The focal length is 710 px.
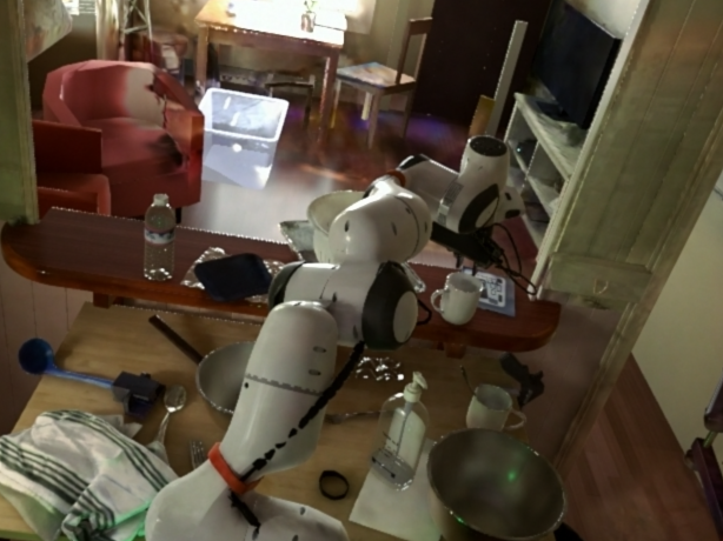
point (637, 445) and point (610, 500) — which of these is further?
point (637, 445)

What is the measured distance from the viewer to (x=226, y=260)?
1.633 m

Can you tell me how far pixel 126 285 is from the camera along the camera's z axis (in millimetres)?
1534

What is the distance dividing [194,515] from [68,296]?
1109 millimetres

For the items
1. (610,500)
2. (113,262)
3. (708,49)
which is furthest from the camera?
(610,500)

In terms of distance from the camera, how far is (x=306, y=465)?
140.0 cm

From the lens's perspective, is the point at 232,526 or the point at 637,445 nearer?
the point at 232,526

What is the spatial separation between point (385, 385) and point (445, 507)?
469 mm

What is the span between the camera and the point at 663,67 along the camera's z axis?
1.472 meters

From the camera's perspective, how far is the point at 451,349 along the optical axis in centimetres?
165.2

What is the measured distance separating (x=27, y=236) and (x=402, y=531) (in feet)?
3.451

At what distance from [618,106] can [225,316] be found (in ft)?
3.425

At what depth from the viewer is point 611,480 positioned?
9.248ft

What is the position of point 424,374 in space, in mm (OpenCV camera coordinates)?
(151, 250, 1704)

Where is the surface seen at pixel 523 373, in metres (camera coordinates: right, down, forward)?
(0.378, 0.241, 1.665)

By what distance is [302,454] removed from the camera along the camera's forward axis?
2.794ft

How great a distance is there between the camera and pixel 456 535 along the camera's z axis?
4.026 feet
